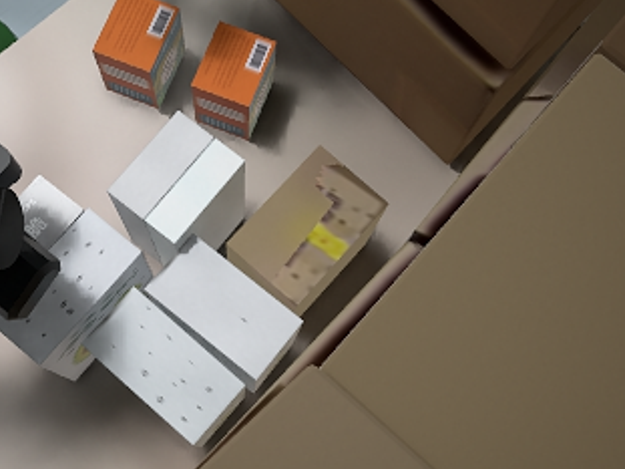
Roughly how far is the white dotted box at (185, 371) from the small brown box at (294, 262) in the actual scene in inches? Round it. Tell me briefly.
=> Roughly 6 in in a straight line.
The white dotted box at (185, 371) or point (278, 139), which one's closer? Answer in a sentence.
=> The white dotted box at (185, 371) is the nearer one.
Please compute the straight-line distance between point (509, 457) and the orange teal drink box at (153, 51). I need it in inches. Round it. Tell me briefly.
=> Approximately 23 in.
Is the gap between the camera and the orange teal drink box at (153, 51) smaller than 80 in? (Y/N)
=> Y
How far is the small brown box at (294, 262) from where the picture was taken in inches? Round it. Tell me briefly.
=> About 31 in.
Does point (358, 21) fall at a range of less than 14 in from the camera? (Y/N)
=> N
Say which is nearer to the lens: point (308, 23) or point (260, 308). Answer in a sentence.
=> Point (260, 308) is in front.
